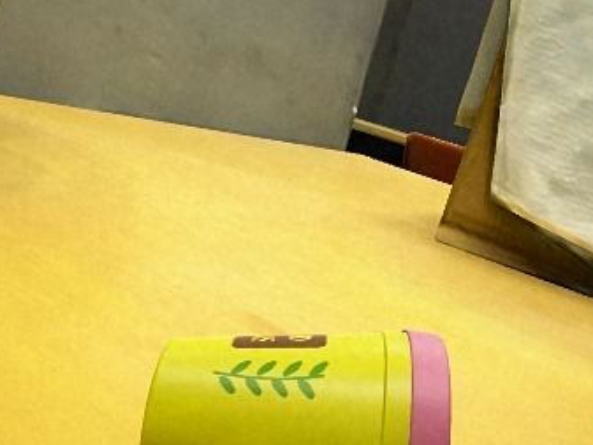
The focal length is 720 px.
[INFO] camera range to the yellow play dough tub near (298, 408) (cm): 13.1
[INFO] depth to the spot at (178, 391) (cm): 13.6
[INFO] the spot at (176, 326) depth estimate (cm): 25.6
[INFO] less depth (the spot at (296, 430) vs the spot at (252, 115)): spot at (296, 430)
